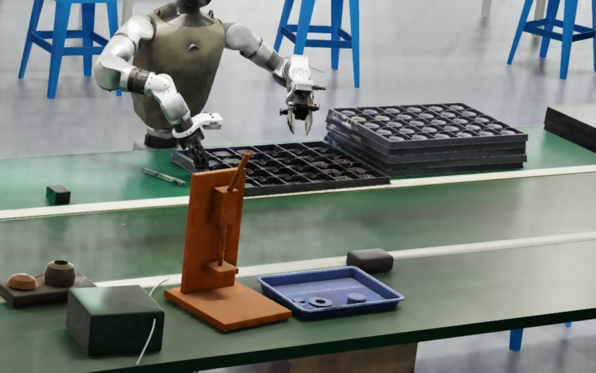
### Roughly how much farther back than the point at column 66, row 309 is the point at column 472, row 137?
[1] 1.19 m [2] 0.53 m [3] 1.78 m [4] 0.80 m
[1]

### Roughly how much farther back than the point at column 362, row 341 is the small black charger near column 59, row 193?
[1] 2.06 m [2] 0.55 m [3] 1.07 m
[2]

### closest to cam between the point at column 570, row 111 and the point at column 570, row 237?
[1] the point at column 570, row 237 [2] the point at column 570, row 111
[1]

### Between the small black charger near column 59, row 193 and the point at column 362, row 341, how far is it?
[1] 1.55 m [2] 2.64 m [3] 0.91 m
[3]

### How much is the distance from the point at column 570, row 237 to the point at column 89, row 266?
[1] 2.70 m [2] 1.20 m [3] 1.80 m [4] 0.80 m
[2]

